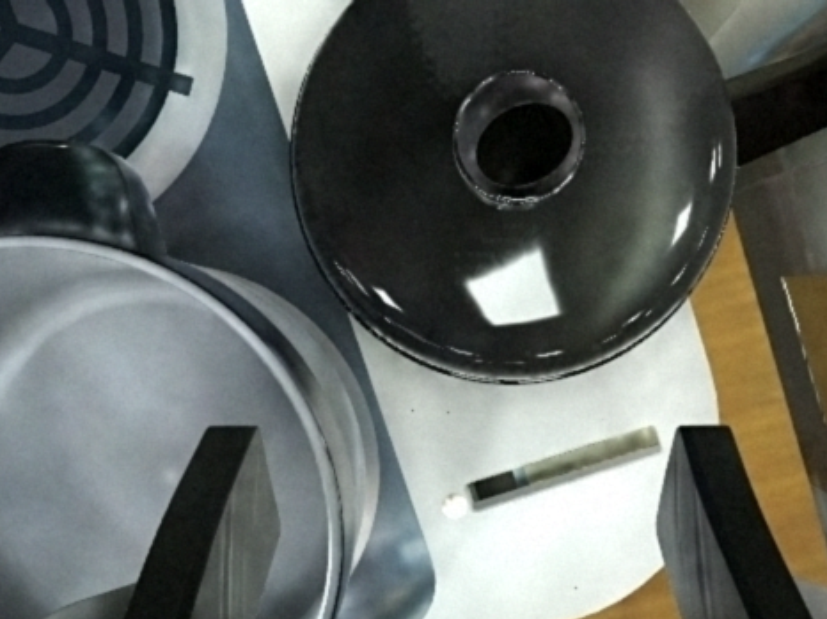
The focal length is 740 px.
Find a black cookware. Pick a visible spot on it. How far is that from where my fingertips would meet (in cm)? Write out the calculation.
Where the fingertips would meet: at (472, 457), depth ≈ 11.0 cm
Black cookware: at (540, 132), depth ≈ 16.5 cm
Forward = object depth - fingertip depth = 16.5 - 11.0 = 5.5 cm
Right of the fingertips ≈ 1.5 cm
Down from the fingertips ≈ -6.5 cm
Distance = √(forward² + right² + down²) = √(5.5² + 1.5² + (-6.5)²) = 8.6 cm
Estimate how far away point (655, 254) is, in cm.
18.4
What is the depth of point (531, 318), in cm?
18.6
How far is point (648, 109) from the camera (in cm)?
18.0
